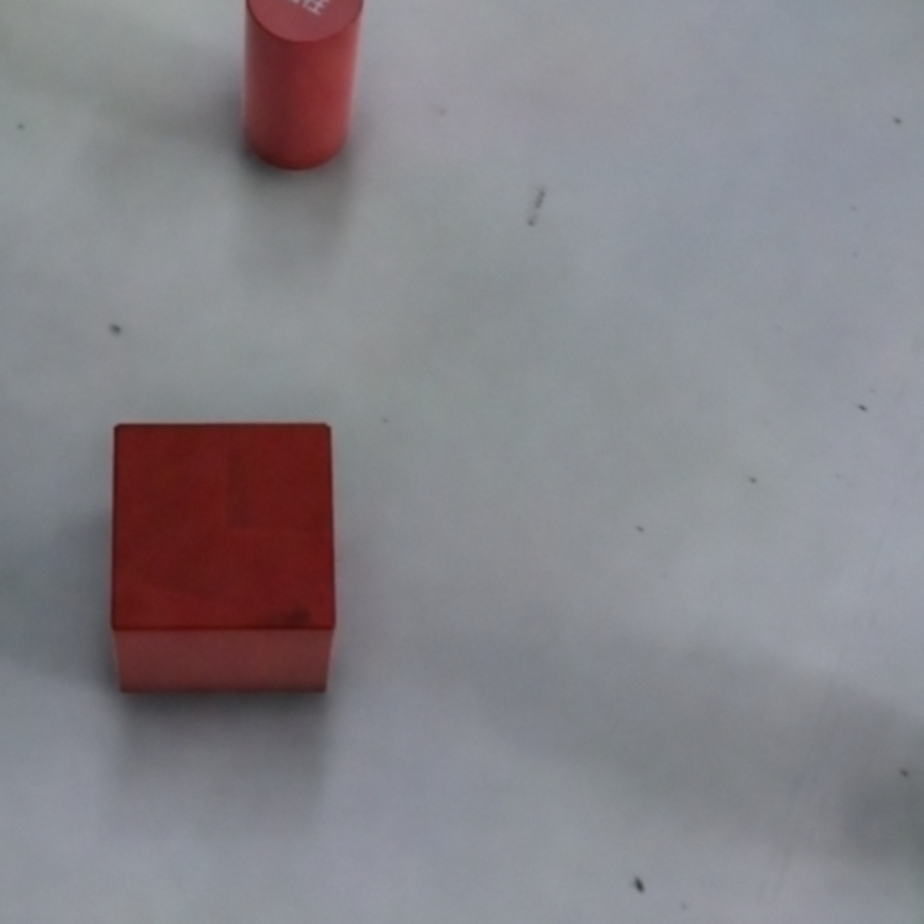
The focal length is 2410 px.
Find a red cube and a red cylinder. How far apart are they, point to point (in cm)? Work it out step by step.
Red cube: at (253, 506), depth ≈ 53.8 cm
Red cylinder: at (282, 79), depth ≈ 58.9 cm
Difference across the image ≈ 10.3 cm
Depth difference = 58.9 − 53.8 = 5.1 cm
Straight-line distance = √(difference across the image² + depth difference²) = √(10.3² + 5.1²) = 11.5 cm
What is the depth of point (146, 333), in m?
0.609
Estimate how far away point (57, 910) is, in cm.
55.1
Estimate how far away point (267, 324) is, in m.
0.610
